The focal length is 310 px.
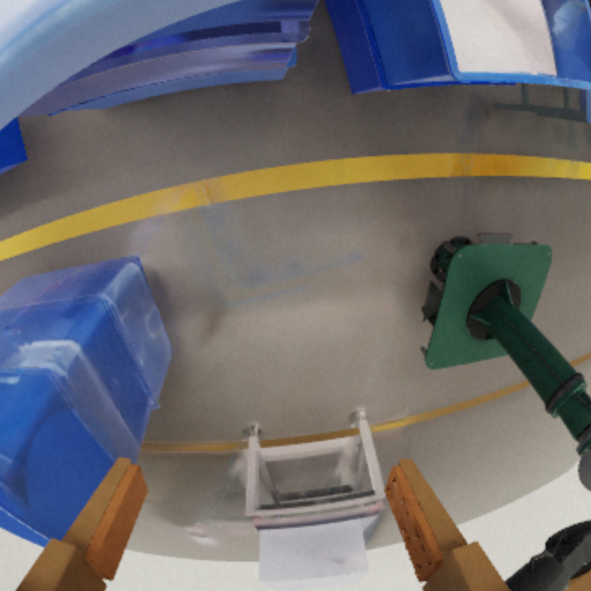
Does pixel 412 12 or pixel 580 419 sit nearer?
pixel 412 12

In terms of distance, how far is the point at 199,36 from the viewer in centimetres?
47.5

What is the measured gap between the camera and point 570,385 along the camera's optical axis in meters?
0.566

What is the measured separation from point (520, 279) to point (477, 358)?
1.184ft

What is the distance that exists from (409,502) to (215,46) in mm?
450

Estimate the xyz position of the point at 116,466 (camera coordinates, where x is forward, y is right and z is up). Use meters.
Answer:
(0.069, -0.050, -0.049)

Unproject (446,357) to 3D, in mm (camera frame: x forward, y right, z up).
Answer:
(1060, 568, -231)

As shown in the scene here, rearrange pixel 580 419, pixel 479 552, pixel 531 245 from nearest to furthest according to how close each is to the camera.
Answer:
pixel 479 552 → pixel 580 419 → pixel 531 245

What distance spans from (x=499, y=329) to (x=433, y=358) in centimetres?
27.3

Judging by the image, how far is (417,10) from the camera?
0.307 metres

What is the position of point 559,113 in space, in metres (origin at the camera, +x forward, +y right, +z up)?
(0.545, 0.755, 0.493)

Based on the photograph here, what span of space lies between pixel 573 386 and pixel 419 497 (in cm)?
86.7

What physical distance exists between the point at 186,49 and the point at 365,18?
1.433ft

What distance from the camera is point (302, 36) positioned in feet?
0.980

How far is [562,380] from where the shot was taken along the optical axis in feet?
1.947

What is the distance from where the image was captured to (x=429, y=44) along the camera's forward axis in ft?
1.098

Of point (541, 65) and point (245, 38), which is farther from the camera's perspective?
point (541, 65)

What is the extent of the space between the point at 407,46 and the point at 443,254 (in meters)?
0.774

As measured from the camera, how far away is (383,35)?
0.452 m

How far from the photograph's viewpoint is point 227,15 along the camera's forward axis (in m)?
0.239

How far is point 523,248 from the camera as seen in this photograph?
849mm

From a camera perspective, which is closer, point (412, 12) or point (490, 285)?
point (412, 12)

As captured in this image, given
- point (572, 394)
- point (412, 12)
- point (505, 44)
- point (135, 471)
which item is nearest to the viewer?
point (135, 471)
